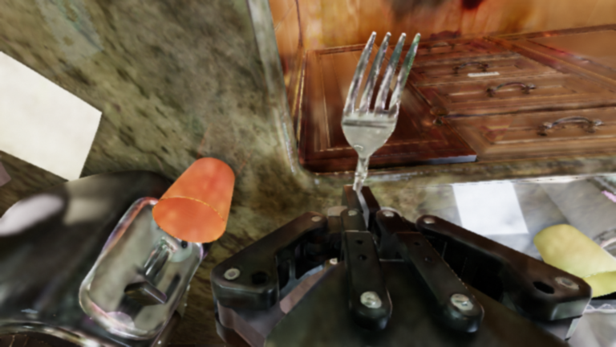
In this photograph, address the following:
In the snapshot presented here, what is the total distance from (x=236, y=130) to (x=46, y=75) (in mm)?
197

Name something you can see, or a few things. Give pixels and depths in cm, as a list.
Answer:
- orange cup (207, 185): 26.7 cm
- silver fork (368, 131): 13.7 cm

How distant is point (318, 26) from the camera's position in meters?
1.02

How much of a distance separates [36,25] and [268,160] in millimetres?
249

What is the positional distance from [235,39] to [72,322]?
0.955ft

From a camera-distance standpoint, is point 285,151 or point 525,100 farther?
point 525,100

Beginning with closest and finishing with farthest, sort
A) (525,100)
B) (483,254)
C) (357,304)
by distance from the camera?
(357,304) → (483,254) → (525,100)

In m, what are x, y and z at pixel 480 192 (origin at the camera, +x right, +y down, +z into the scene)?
(0.241, 0.026, 0.346)

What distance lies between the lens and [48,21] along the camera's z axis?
0.737ft

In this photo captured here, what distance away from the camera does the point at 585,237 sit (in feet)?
1.17

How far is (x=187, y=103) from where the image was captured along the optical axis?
10.69 inches

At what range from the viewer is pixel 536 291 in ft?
0.26

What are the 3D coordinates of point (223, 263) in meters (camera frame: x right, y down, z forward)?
(-0.030, 0.032, 0.087)

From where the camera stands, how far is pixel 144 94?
10.48 inches

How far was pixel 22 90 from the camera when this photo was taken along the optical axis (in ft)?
0.86

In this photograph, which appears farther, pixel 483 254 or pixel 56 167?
pixel 56 167

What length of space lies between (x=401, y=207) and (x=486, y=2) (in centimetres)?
107.8

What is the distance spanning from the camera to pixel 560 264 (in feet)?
1.15
